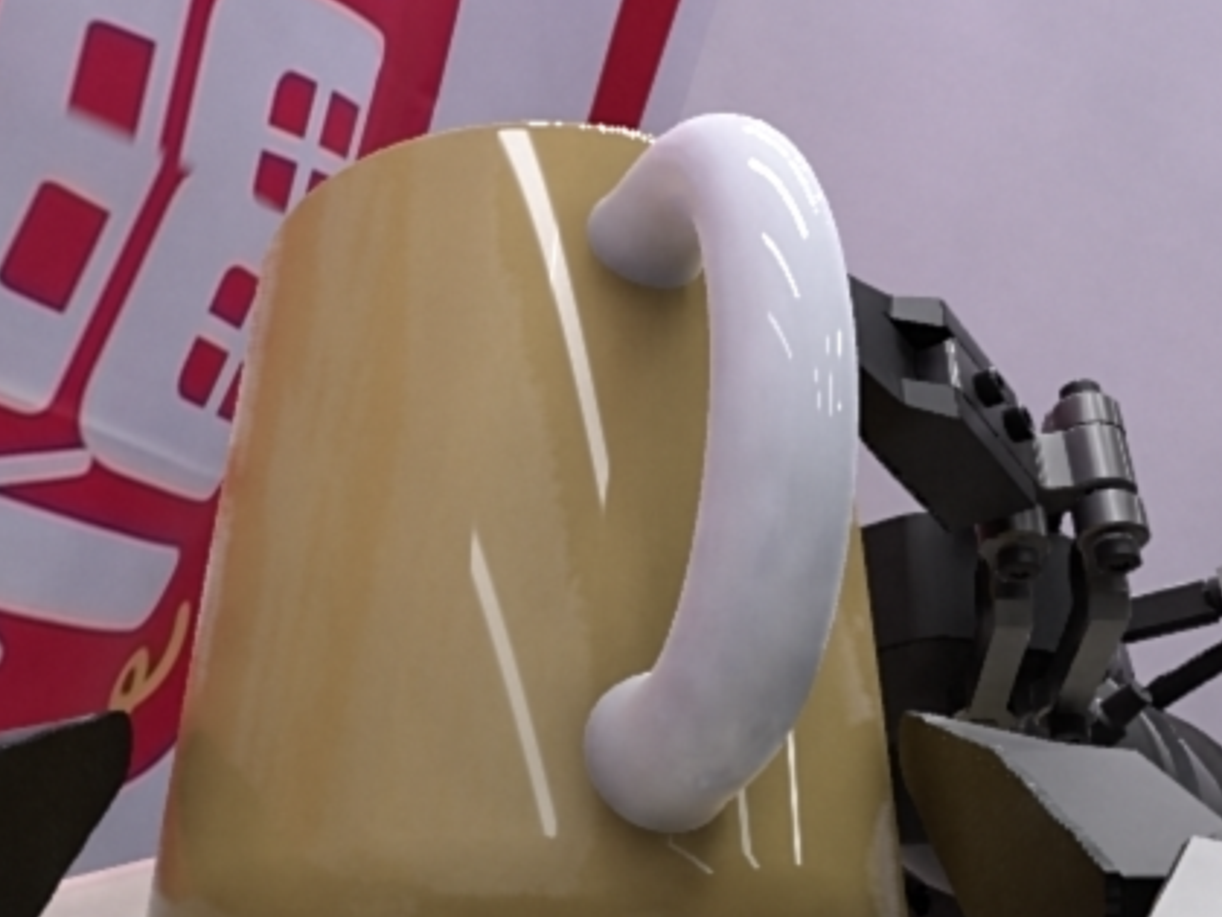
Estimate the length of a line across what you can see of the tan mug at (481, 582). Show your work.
True size: about 7.5 cm
Endpoints: (207, 577), (866, 590)
Size in the image = sqrt((866 - 207)^2 + (590 - 577)^2) = 659 px
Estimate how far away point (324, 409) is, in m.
0.150
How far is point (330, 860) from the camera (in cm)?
11.8
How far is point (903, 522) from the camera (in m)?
0.227
